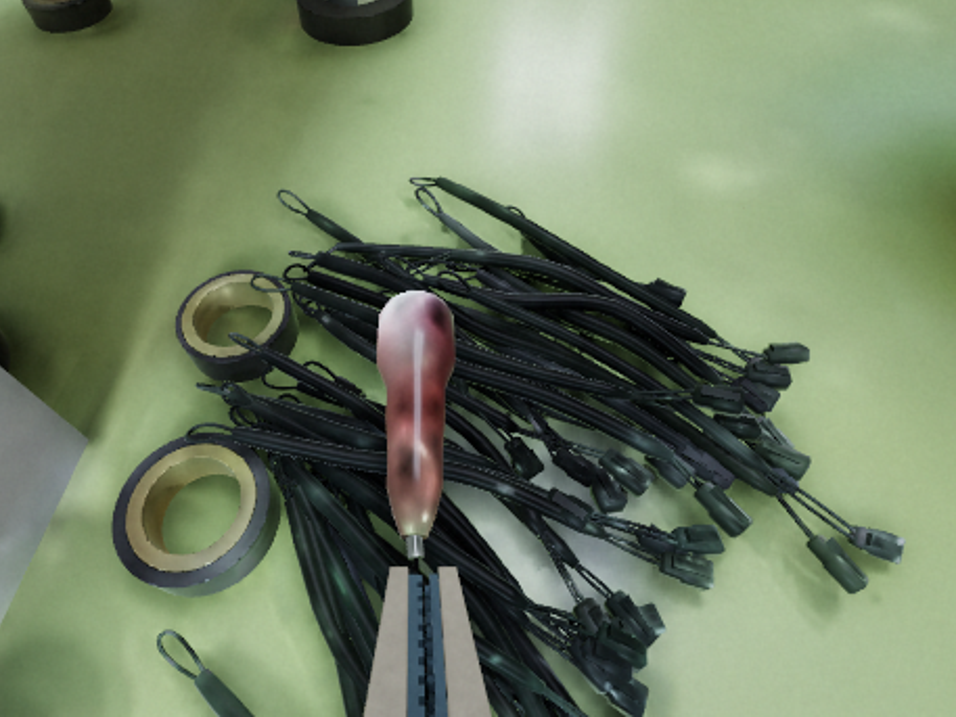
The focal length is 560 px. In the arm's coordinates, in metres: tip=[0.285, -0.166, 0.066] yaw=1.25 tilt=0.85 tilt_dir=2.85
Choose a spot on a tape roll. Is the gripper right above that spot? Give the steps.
Tape roll: at (241, 540)
Where the gripper would land: (427, 642)
Offset right in the picture ≈ -0.061 m
Offset up in the picture ≈ 0.028 m
Picture right, in the arm's axes = (cos(yaw), sin(yaw)) = (cos(1.25), sin(1.25)) = (0.315, 0.949)
Picture up, in the arm's axes = (-sin(yaw), cos(yaw)) = (-0.949, 0.315)
Move = offset right · picture right + offset up · picture up = -0.061 · (0.315, 0.949) + 0.028 · (-0.949, 0.315) = (-0.046, -0.049) m
Target = tip + move = (0.285, -0.166) + (-0.046, -0.049) = (0.239, -0.215) m
Distance to move = √((-0.046)² + (-0.049)²) = 0.067 m
Lined up (within 0.02 m)? 0.067 ≥ 0.02, so no
